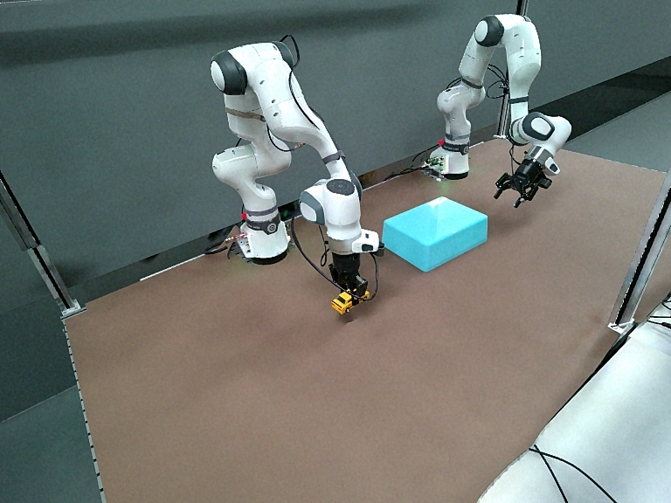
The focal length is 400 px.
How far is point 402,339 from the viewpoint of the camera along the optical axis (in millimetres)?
1107

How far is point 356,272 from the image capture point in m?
1.07

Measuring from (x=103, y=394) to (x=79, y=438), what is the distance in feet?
3.34

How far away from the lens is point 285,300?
1283 mm

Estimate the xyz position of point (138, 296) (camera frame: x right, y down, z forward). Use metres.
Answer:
(-0.668, 0.153, 1.360)

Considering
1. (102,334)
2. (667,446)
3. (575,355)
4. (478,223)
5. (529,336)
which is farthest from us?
(478,223)

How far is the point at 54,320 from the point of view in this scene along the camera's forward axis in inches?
70.83

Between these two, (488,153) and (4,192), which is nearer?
(4,192)

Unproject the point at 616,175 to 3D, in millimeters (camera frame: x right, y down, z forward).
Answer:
(1308, -356, 1869)

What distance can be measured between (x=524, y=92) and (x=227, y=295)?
132.2cm

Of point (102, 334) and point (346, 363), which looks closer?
point (346, 363)

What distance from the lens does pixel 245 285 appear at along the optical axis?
1.37 m

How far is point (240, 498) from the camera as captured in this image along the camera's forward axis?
787 millimetres

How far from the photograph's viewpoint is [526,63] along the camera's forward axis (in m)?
1.41

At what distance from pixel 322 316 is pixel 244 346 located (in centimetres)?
24.3

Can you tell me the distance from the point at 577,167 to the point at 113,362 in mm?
2128

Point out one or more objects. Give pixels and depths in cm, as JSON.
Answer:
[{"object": "light blue storage box", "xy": [446, 232], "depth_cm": 136.0}]

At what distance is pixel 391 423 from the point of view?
0.90 metres
